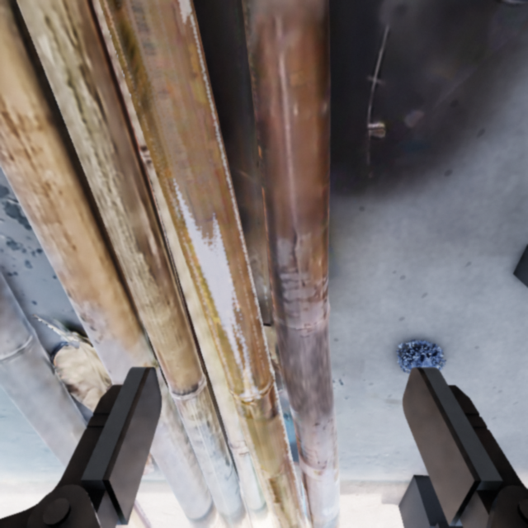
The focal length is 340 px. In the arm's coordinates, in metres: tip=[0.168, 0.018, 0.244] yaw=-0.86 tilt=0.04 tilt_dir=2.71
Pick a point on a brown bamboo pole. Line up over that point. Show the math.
Brown bamboo pole: at (178, 58)
Spot straight below the gripper: (280, 170)
Offset right in the picture ~ -0.083 m
Offset up in the picture ~ 0.095 m
Picture right, in the arm's axes = (cos(yaw), sin(yaw)) = (cos(-0.86), sin(-0.86)) = (0.652, -0.758)
Picture up, in the arm's axes = (-sin(yaw), cos(yaw)) = (0.758, 0.652)
Move = offset right * picture right + offset up * picture up = -0.083 * (0.652, -0.758) + 0.095 * (0.758, 0.652) = (0.018, 0.125) m
Target = tip + move = (0.168, 0.018) + (0.018, 0.125) = (0.186, 0.143) m
Distance to move = sqrt(0.018**2 + 0.125**2) = 0.126 m
Already lined up (within 0.02 m)? 0.126 >= 0.02, so no
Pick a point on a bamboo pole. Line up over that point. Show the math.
Bamboo pole: at (88, 59)
Spot straight below the gripper: (280, 170)
Offset right in the picture ~ -0.175 m
Offset up in the picture ~ 0.094 m
Picture right, in the arm's axes = (cos(yaw), sin(yaw)) = (cos(-0.86), sin(-0.86)) = (0.652, -0.758)
Picture up, in the arm's axes = (-sin(yaw), cos(yaw)) = (0.758, 0.652)
Move = offset right * picture right + offset up * picture up = -0.175 * (0.652, -0.758) + 0.094 * (0.758, 0.652) = (-0.043, 0.194) m
Target = tip + move = (0.168, 0.018) + (-0.043, 0.194) = (0.125, 0.212) m
Distance to move = sqrt((-0.043)**2 + 0.194**2) = 0.199 m
Already lined up (within 0.02 m)? 0.199 >= 0.02, so no
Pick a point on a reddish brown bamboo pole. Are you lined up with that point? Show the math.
Reddish brown bamboo pole: at (299, 187)
Spot straight below the gripper: (280, 170)
Offset right in the picture ~ 0.020 m
Offset up in the picture ~ -0.017 m
Picture right, in the arm's axes = (cos(yaw), sin(yaw)) = (cos(-0.86), sin(-0.86)) = (0.652, -0.758)
Picture up, in the arm's axes = (-sin(yaw), cos(yaw)) = (0.758, 0.652)
Move = offset right * picture right + offset up * picture up = 0.020 * (0.652, -0.758) + (-0.017) * (0.758, 0.652) = (0.000, -0.026) m
Target = tip + move = (0.168, 0.018) + (0.000, -0.026) = (0.168, -0.008) m
Distance to move = sqrt(0.000**2 + (-0.026)**2) = 0.026 m
Lined up (within 0.02 m)? 0.026 >= 0.02, so no
